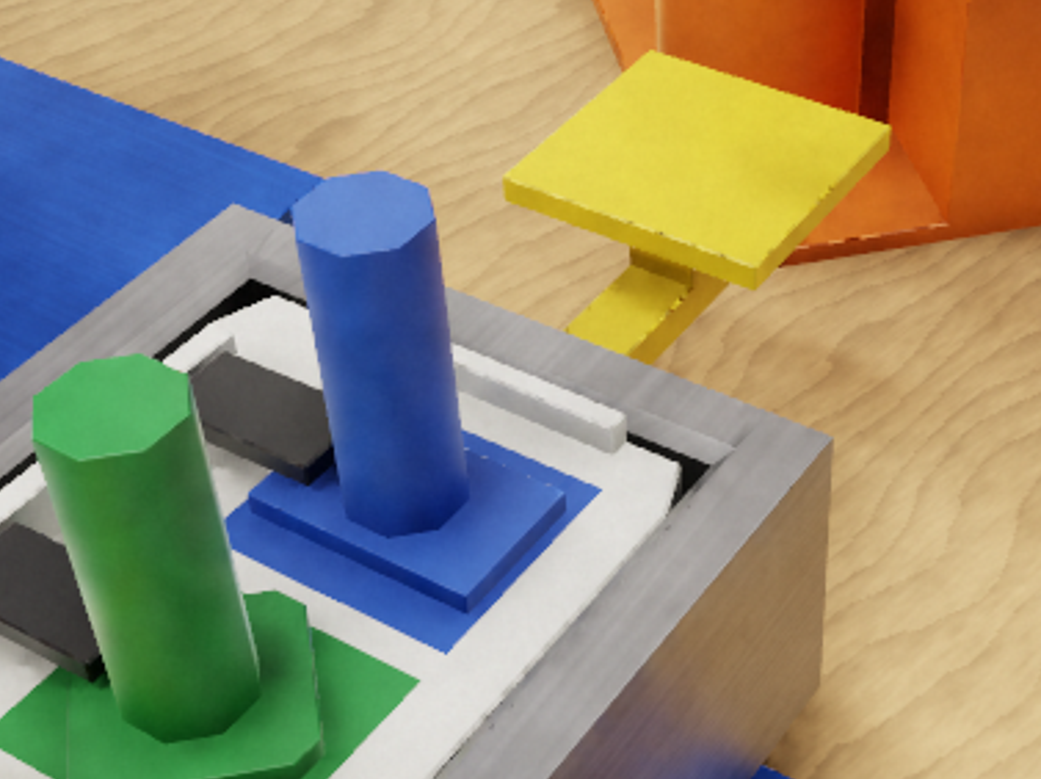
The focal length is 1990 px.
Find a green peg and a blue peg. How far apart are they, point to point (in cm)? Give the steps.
Green peg: at (120, 448), depth ≈ 16.2 cm
Blue peg: at (426, 498), depth ≈ 20.2 cm
Offset in the image plane ≈ 2.0 cm
Depth offset = 20.2 - 16.2 = 4.0 cm
Distance = √(offset in the image plane² + depth offset²) = √(2.0² + 4.0²) = 4.5 cm
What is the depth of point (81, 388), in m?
0.17
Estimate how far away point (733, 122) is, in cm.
26.4
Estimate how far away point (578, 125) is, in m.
0.26
